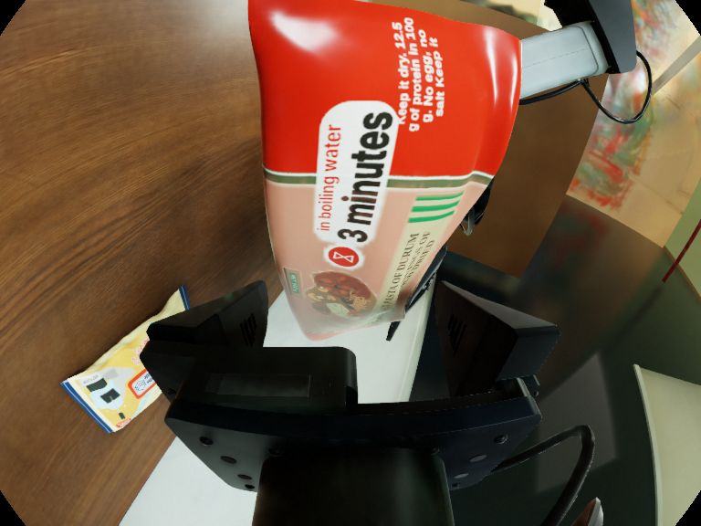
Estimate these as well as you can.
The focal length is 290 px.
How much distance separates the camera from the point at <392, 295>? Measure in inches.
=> 5.5 inches.
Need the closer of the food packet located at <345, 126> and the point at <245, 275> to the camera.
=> The food packet located at <345, 126>.
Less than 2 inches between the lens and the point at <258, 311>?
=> No.
